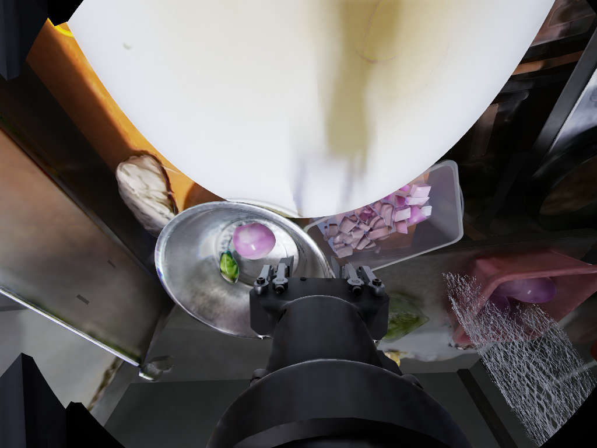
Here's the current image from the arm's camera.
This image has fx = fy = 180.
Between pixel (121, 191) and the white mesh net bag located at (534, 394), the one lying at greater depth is pixel (121, 191).
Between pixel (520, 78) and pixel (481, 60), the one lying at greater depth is pixel (520, 78).
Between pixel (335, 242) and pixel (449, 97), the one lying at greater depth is pixel (335, 242).
